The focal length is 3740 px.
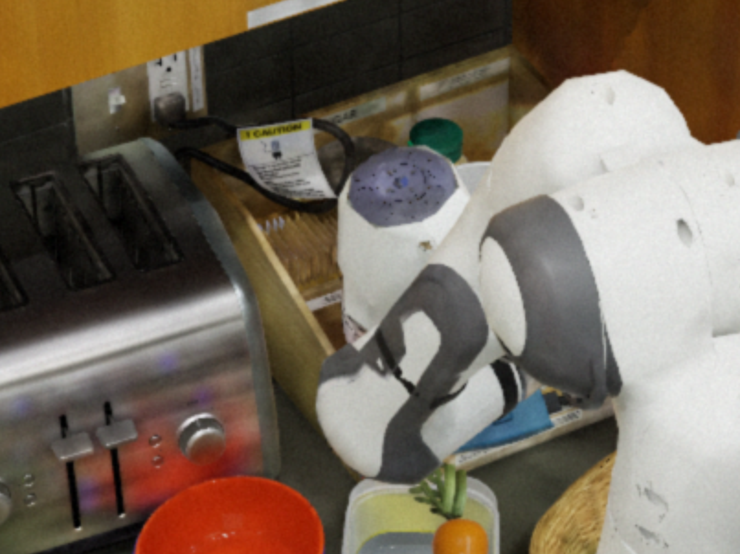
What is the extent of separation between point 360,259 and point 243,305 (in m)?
0.330

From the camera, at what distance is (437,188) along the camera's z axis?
7.894 feet

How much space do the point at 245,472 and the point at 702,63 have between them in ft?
1.513

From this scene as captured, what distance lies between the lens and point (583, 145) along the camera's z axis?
2.092 metres

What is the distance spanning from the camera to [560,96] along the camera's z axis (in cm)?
211.1

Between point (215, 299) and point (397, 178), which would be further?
point (215, 299)

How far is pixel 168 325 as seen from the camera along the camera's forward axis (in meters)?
2.736

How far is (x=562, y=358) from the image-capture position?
200.8 centimetres

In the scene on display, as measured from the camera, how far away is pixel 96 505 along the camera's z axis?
2774 mm

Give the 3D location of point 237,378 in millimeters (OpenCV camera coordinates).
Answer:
(-98, 75, 2768)

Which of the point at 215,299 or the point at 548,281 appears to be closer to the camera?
the point at 548,281

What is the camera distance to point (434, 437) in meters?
2.371

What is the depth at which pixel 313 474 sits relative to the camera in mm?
2893

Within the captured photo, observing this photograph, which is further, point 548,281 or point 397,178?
point 397,178

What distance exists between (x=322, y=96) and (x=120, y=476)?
42.6cm

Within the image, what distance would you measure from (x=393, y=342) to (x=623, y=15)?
683mm

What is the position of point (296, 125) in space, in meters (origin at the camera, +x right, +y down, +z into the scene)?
(-0.056, -0.116, 2.874)
